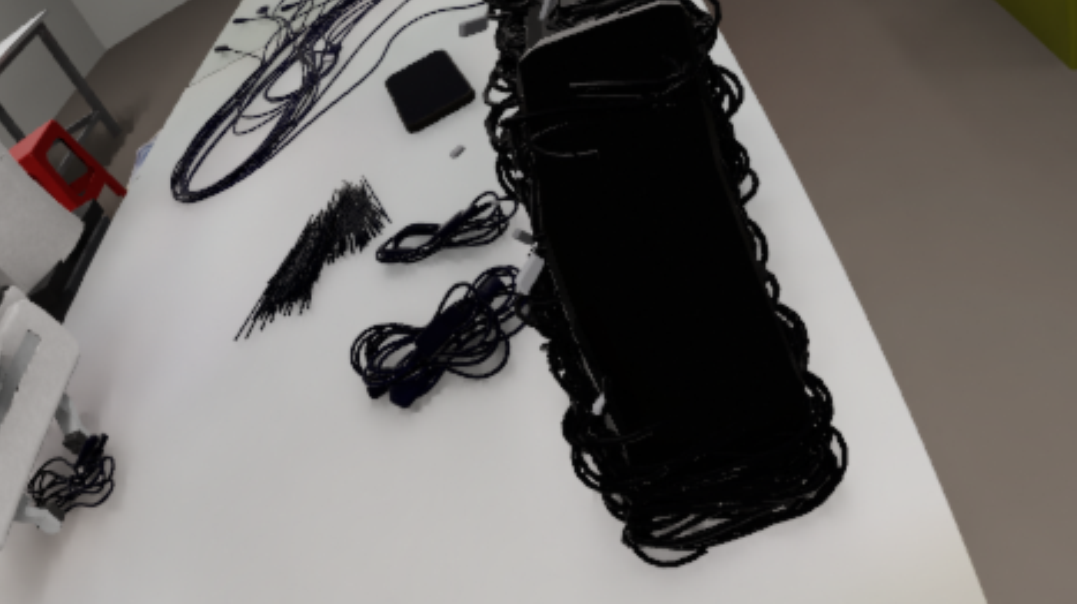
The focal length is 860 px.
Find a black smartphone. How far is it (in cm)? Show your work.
Position in the image: (450, 91)
Endpoints: (396, 108), (461, 72)
Apparent size = √((461 - 396)² + (108 - 72)²) = 74 px
Actual size ≈ 7.0 cm
Depth = focal length × actual size / apparent size = 860 × 7.0 / 74 = 81.4 cm
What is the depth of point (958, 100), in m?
1.679
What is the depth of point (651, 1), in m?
0.345
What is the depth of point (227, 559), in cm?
48.1
